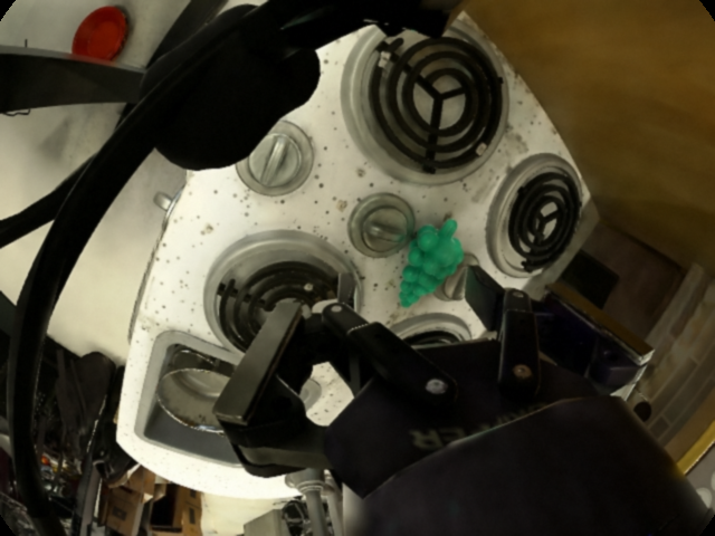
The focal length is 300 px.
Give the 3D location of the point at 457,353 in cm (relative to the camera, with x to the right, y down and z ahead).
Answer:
(3.2, 2.8, 9.0)

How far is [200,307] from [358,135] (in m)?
0.19

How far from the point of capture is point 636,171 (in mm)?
161

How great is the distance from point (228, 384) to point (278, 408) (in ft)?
0.05

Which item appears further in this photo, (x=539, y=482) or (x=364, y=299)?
(x=364, y=299)

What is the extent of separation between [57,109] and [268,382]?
3.313 ft

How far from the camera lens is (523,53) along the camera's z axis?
0.521 feet

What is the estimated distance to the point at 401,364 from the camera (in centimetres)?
7.8

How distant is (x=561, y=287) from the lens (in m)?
0.11

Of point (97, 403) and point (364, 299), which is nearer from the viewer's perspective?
point (364, 299)

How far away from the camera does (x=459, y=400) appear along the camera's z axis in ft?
0.23

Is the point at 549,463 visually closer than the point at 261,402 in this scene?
Yes

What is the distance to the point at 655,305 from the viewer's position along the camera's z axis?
199 millimetres

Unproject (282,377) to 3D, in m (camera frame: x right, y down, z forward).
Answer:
(-0.024, 0.035, 0.089)

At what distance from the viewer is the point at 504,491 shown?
2.7 cm

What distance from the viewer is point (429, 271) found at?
0.706 feet

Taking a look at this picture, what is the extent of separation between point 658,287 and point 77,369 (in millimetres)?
1393
